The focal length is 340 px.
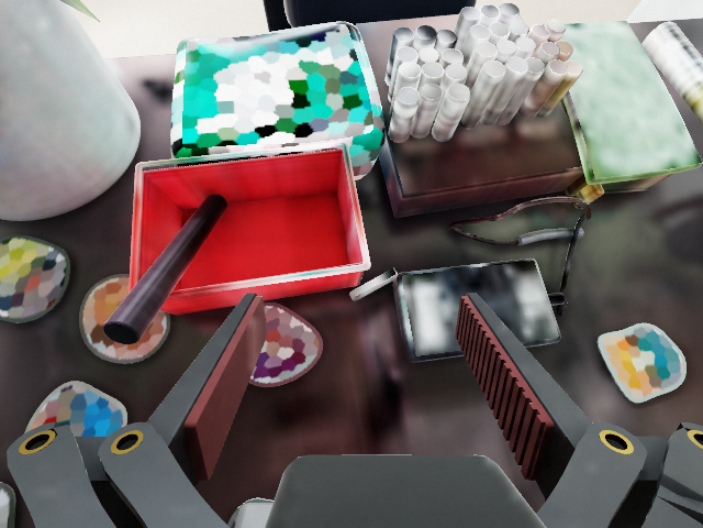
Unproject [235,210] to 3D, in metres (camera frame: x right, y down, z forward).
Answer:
(-0.093, -0.043, 0.268)

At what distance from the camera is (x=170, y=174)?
226mm

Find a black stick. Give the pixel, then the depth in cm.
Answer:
(132, 310), 16.0 cm

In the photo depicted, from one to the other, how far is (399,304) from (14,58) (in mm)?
259

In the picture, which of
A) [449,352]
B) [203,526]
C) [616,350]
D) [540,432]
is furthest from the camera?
[616,350]

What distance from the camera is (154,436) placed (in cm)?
7.4

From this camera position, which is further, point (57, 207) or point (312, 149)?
point (57, 207)

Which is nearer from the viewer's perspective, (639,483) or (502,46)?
(639,483)

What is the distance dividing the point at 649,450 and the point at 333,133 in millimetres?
226

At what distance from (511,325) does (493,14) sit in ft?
0.71

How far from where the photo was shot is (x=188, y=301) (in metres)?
0.21

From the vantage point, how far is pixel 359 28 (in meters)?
0.30

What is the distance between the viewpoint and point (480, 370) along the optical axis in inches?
4.91

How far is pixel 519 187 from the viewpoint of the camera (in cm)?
26.6

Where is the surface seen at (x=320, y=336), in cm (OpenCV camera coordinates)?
(-2.2, 5.1, 24.0)

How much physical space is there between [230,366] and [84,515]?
51mm

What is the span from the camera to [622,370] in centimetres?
24.1

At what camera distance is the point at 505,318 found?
0.23 m
